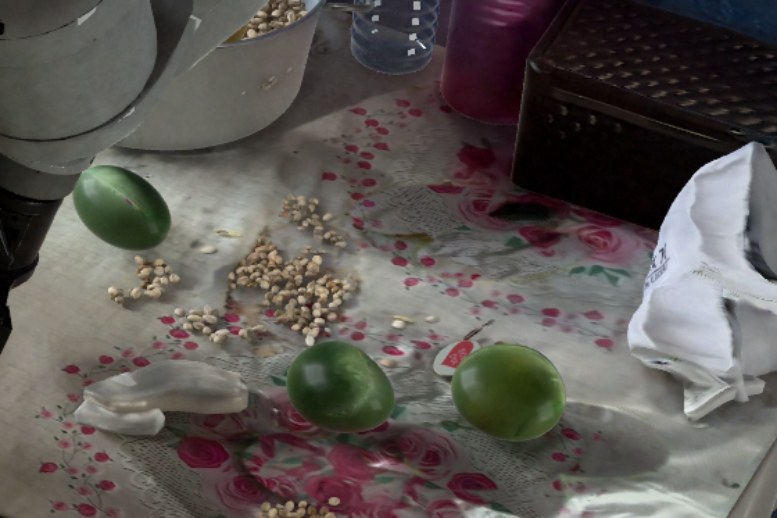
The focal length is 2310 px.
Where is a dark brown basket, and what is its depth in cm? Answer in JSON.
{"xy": [634, 193], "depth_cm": 187.5}
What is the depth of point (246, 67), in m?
1.838
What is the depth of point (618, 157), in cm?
186.0
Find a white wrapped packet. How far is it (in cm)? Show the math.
Location: (124, 414)
Edges: (76, 420), (241, 375)
Apparent size = √((241 - 76)² + (420 - 375)²) = 171 px
Real size ≈ 12.1 cm
Distance = focal length · real size / apparent size = 2310 · 12.1 / 171 = 163.5 cm
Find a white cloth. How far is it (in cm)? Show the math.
Location: (730, 227)
Edges: (671, 206), (770, 371)
Apparent size = √((770 - 671)² + (371 - 206)²) = 192 px
Real size ≈ 14.7 cm
Distance = focal length · real size / apparent size = 2310 · 14.7 / 192 = 176.9 cm
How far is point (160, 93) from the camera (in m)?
1.200
